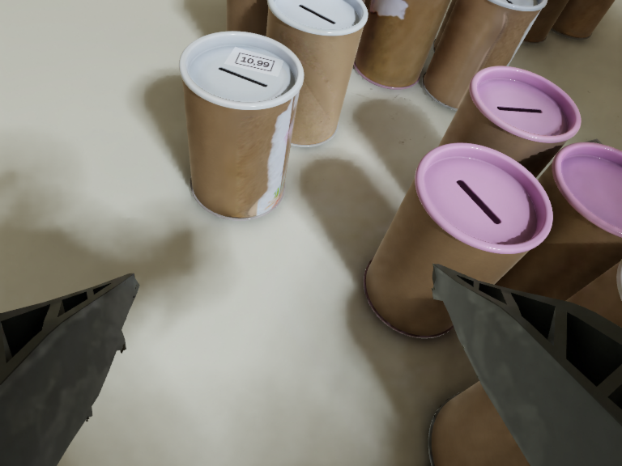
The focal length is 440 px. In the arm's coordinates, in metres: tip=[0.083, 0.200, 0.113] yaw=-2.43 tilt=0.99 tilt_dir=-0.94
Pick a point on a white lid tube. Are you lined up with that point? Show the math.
White lid tube: at (232, 154)
Going straight down, the gripper lands at: (257, 417)
Offset right in the picture ≈ -0.022 m
Offset up in the picture ≈ 0.137 m
Picture right, in the arm's axes = (cos(yaw), sin(yaw)) = (cos(-2.43), sin(-2.43)) = (-0.757, -0.653)
Picture up, in the arm's axes = (-sin(yaw), cos(yaw)) = (0.653, -0.757)
Move = offset right × picture right + offset up × picture up = -0.022 × (-0.757, -0.653) + 0.137 × (0.653, -0.757) = (0.106, -0.089) m
New position = tip + move = (0.083, 0.200) + (0.106, -0.089) = (0.189, 0.111) m
Distance to move = √(0.106² + (-0.089)²) = 0.138 m
Lined up (within 0.02 m)? 0.138 ≥ 0.02, so no
